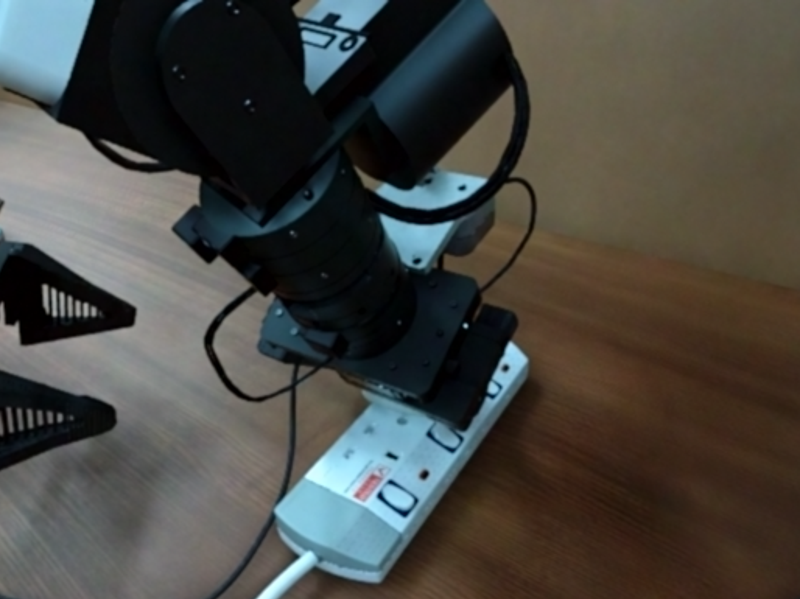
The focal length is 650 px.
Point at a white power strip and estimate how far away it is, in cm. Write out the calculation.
Pixel: (371, 473)
Endpoints: (360, 417), (451, 482)
Span in pixels = √((451 - 360)² + (482 - 417)²) = 112 px
Real span ≈ 6.8 cm
Depth = focal length × real span / span in pixels = 650 × 6.8 / 112 = 39.5 cm
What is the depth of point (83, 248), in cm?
67.2
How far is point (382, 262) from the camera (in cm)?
27.3
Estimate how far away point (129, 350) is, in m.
0.526
